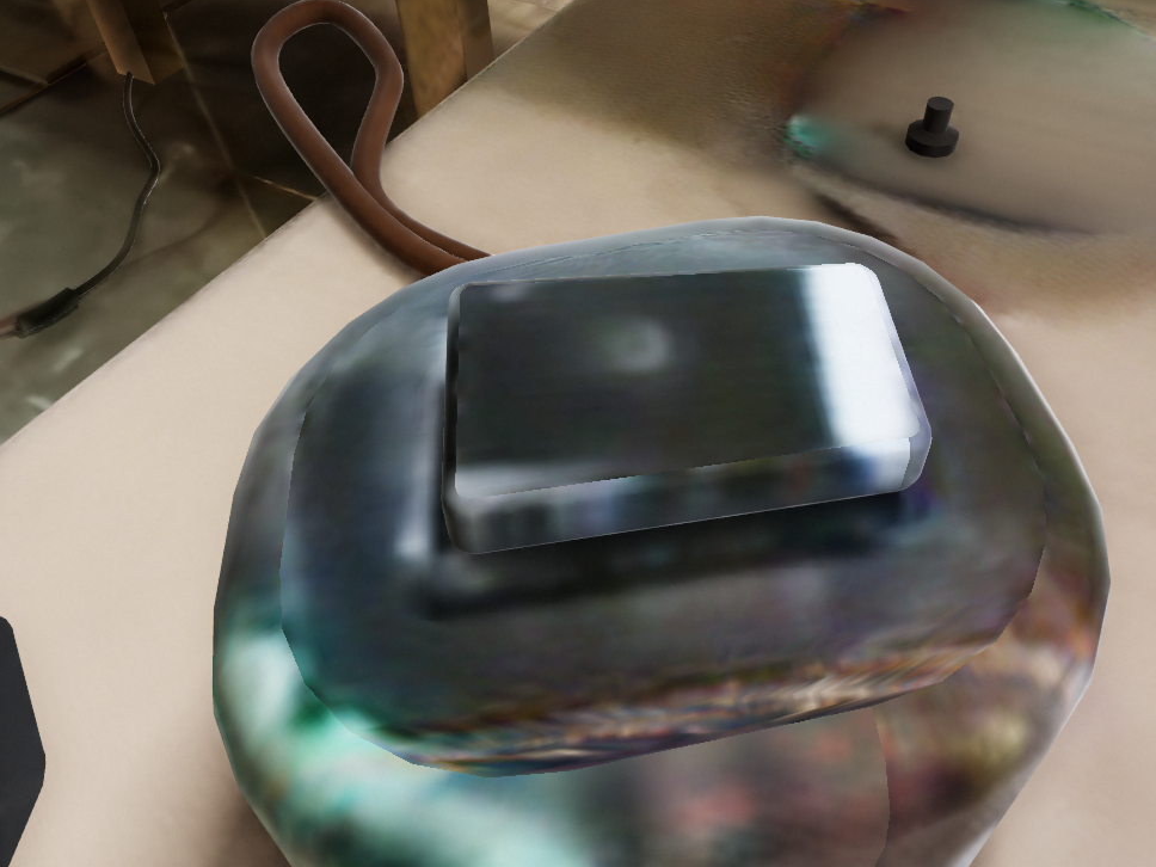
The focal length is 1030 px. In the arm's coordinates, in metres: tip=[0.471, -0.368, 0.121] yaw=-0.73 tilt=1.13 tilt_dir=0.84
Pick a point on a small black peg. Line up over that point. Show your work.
Small black peg: pixel (927, 143)
Spot straight below the gripper: (632, 816)
Error right in the picture ≈ 0.046 m
Error up in the picture ≈ 0.102 m
Picture right, in the arm's axes = (cos(yaw), sin(yaw)) = (cos(-0.73), sin(-0.73)) = (0.745, -0.667)
Picture up, in the arm's axes = (-sin(yaw), cos(yaw)) = (0.667, 0.745)
Move = error right · picture right + error up · picture up = 0.046 · (0.745, -0.667) + 0.102 · (0.667, 0.745) = (0.102, 0.045) m
Goal = tip + move = (0.471, -0.368) + (0.102, 0.045) = (0.573, -0.323) m
Distance to move = √(0.102² + 0.045²) = 0.111 m
Lined up already (within 0.02 m)? 0.111 ≥ 0.02, so no
